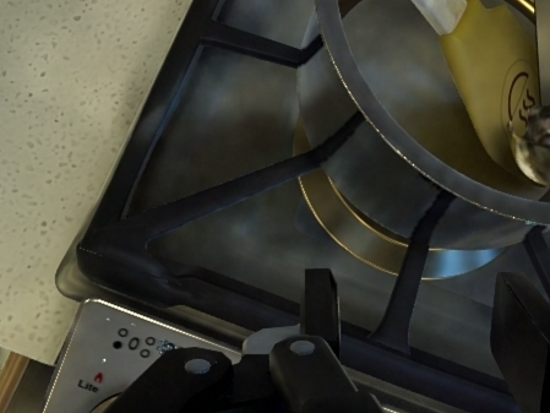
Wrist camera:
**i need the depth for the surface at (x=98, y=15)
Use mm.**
Approximately 372 mm

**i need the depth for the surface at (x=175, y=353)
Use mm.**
Approximately 123 mm

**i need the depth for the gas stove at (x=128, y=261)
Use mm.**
Approximately 298 mm

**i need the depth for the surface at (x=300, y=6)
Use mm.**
Approximately 398 mm

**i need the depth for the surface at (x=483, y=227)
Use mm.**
Approximately 259 mm

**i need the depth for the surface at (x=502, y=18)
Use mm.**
Approximately 282 mm

